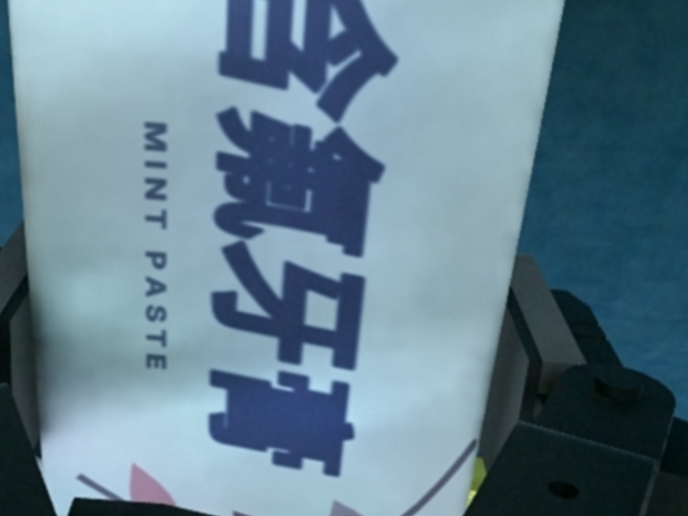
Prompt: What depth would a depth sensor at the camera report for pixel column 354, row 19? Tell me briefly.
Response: It's about 10.9 cm away.

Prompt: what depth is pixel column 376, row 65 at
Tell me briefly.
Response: Maybe 11.1 cm.

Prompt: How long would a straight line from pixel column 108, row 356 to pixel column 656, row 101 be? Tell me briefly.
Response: Straight line: 18.4 cm.

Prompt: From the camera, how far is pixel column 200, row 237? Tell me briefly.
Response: Depth: 12.1 cm.

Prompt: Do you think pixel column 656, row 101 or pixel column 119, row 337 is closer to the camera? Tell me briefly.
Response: Pixel column 119, row 337.

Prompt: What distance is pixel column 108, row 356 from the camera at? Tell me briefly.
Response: Close to 12.9 cm.

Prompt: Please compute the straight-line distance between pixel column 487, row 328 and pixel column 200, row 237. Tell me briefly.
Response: It's about 3.5 cm.

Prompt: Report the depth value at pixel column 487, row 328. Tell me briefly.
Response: Approximately 12.8 cm.

